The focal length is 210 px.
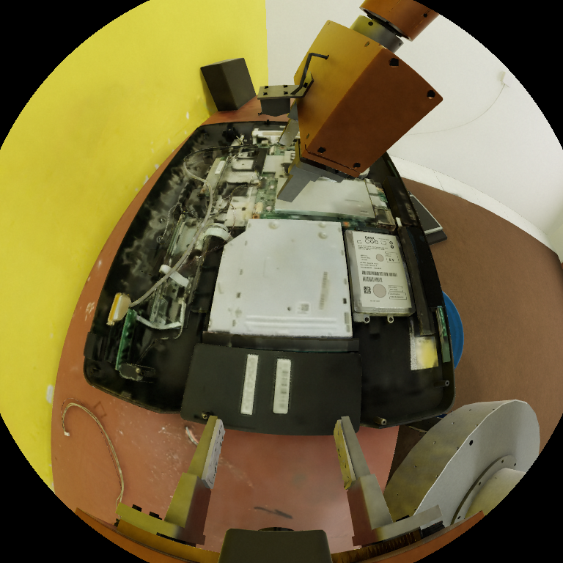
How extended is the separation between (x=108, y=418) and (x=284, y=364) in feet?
0.729

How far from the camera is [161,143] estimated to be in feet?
1.170

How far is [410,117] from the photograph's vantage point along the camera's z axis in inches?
2.97

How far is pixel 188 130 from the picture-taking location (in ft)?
1.415

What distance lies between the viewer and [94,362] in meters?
0.151

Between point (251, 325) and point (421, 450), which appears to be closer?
point (251, 325)

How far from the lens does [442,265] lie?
79.4cm

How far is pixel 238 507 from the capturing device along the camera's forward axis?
121 millimetres

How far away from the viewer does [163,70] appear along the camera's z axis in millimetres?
247

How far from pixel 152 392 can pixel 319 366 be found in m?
0.156

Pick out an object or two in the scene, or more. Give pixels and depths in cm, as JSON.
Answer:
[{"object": "silver hard drive", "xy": [385, 280], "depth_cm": 20.5}, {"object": "white optical disc drive", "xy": [271, 272], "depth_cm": 20.6}, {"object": "black box", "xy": [227, 92], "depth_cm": 41.9}]

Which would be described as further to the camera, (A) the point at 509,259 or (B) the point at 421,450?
(A) the point at 509,259

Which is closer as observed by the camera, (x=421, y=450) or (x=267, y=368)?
(x=267, y=368)

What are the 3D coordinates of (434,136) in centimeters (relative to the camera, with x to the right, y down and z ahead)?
(102.8, -97.4, 94.5)

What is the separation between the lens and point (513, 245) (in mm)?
880

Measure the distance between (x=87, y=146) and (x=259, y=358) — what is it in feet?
1.278

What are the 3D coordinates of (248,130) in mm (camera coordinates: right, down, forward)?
(-67, -301, 352)
